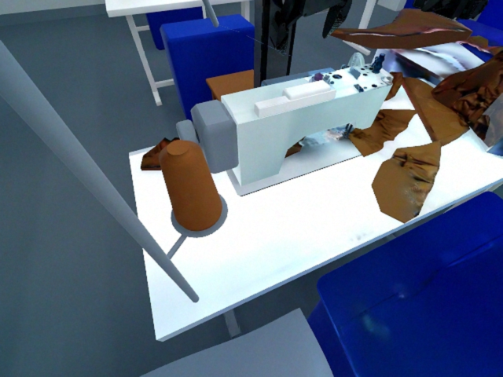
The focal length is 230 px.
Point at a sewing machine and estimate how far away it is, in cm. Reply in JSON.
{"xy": [285, 106], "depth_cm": 47.1}
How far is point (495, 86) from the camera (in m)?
0.719
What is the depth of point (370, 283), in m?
0.555
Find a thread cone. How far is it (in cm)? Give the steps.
Location: (194, 174)
Edge pixels: (168, 192), (212, 177)
Span in the image = √((212 - 168)² + (192 - 177)²) = 46 px
Real span ≈ 5.0 cm
Distance = focal length · real span / span in the image = 230 · 5.0 / 46 = 25.0 cm
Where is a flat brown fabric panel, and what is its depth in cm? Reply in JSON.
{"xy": [427, 105], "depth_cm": 83.7}
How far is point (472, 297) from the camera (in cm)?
53.7
